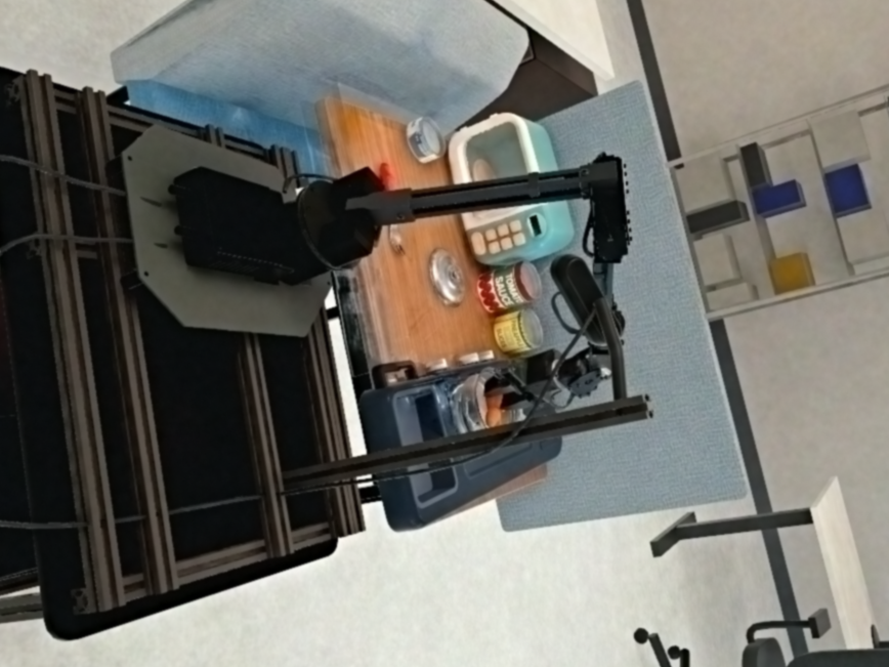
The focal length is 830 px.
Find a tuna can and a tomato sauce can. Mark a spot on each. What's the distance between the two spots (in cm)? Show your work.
Tuna can: pixel (422, 140), depth ~ 124.6 cm
Tomato sauce can: pixel (509, 281), depth ~ 130.9 cm
Offset across the image ~ 24.8 cm
Depth offset = 130.9 - 124.6 = 6.3 cm
Distance = sqrt(offset across the image**2 + depth offset**2) = sqrt(24.8**2 + 6.3**2) = 25.6 cm
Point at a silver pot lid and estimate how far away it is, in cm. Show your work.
Pixel: (443, 277)
Opposite edges: (436, 248), (456, 307)
Span in pixels = sqrt((456 - 436)**2 + (307 - 248)**2) = 62 px
Real span ~ 9.4 cm
Distance = focal length * real span / span in pixels = 830 * 9.4 / 62 = 125.8 cm
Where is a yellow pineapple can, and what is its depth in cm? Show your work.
Pixel: (525, 326)
Opposite edges: (512, 312), (523, 351)
Span in pixels = sqrt((523 - 512)**2 + (351 - 312)**2) = 41 px
Real span ~ 6.5 cm
Distance = focal length * real span / span in pixels = 830 * 6.5 / 41 = 131.6 cm
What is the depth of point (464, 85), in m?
1.412
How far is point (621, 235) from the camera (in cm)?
79.2
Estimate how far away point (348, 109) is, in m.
1.144
